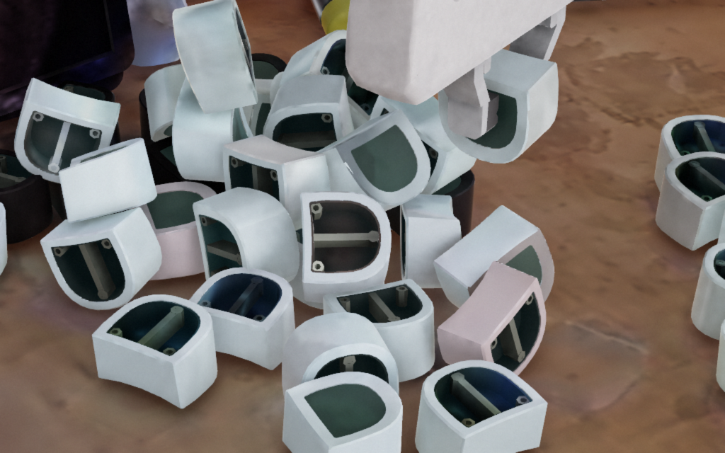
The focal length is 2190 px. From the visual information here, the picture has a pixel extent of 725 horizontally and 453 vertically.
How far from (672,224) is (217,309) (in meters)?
0.25

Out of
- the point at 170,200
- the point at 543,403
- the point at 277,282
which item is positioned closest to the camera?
the point at 543,403

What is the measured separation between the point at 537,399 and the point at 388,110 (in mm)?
197

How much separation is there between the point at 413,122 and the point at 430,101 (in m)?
0.02

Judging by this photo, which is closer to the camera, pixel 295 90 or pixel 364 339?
pixel 364 339

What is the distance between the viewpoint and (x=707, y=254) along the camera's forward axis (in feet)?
3.38

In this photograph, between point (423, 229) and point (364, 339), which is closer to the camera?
point (364, 339)

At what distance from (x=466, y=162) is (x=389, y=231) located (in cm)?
8.9

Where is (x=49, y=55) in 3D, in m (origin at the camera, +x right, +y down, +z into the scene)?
(-0.170, -0.093, 1.191)

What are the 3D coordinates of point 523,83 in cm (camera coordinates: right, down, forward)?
(7.2, -6.4, 97.3)

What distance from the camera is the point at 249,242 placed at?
1.01m

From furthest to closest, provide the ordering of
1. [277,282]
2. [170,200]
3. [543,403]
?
[170,200]
[277,282]
[543,403]

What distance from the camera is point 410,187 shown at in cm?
104.7

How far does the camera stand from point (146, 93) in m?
1.13

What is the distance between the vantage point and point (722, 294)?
39.80 inches

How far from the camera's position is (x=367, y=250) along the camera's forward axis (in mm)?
1010

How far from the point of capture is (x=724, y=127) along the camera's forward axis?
1147 mm

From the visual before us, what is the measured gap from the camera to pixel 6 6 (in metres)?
1.17

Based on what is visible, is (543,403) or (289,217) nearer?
(543,403)

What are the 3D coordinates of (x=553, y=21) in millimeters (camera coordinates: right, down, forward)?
(87, -93, 995)

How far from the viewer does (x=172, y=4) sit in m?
1.24

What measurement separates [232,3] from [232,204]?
0.10m

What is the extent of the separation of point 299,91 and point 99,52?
0.583 feet
